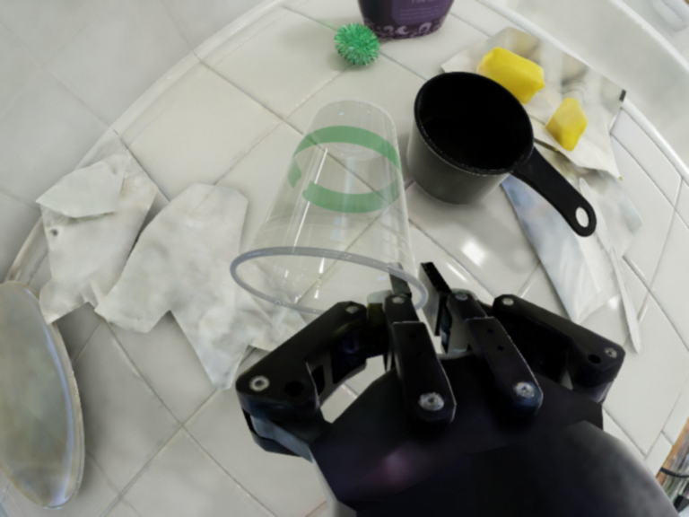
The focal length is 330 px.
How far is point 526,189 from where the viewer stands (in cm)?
21.1

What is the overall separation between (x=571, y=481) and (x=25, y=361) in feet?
1.287

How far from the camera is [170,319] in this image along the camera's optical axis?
21.5 centimetres

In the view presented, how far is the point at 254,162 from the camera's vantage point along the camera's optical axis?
238mm

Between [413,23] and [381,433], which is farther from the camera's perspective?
[413,23]

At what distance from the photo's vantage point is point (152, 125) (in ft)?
0.832

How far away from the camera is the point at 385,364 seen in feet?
0.402

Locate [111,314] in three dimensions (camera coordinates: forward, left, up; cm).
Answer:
(18.4, 16.0, -3.9)

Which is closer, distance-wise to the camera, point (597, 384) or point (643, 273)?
point (597, 384)

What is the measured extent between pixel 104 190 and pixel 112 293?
0.087 meters

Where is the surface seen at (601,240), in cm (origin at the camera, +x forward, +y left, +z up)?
(20.8, -20.8, 1.5)

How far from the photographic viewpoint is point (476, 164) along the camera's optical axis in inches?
8.93

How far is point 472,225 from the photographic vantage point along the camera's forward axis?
0.723ft

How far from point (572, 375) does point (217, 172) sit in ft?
0.836

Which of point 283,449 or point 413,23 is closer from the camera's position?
point 283,449

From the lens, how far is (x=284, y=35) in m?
0.269

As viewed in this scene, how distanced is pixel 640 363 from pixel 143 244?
41.3 centimetres
